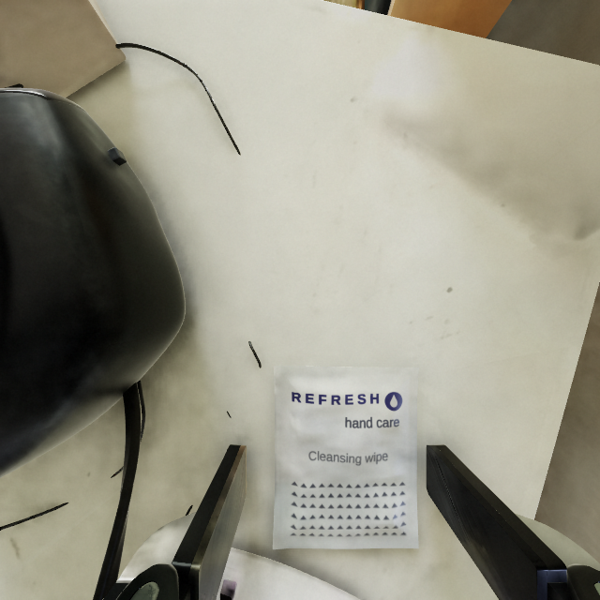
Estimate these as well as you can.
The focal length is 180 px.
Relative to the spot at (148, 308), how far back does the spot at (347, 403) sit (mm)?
25 mm, approximately.
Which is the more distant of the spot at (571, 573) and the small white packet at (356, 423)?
The small white packet at (356, 423), I'd say.
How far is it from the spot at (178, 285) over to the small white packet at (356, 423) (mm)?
Straight line: 95 mm.
